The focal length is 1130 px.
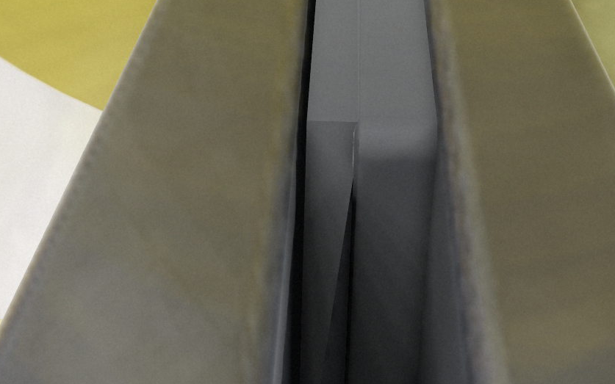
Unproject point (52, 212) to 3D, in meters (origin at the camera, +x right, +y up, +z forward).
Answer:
(-0.052, -0.004, 0.228)

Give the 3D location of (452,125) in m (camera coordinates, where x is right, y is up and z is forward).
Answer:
(0.005, 0.002, 0.039)

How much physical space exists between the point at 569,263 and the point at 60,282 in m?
0.014

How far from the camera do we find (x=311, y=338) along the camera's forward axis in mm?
43

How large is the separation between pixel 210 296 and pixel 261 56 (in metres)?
0.014

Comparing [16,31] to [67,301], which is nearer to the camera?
[67,301]

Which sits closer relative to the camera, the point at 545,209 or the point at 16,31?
the point at 545,209

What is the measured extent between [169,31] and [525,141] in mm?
15

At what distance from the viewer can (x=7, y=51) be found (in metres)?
0.125

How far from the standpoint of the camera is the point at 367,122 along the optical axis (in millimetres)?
41

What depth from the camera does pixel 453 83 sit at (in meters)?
0.041

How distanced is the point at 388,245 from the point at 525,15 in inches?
0.45

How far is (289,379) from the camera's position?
0.042 m

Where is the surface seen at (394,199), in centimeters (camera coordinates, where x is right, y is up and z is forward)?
(0.3, 0.0, 4.1)

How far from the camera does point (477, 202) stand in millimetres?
35

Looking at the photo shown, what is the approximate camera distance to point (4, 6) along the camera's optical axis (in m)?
0.116

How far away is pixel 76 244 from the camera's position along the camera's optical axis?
3.3cm

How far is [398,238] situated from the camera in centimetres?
4.2
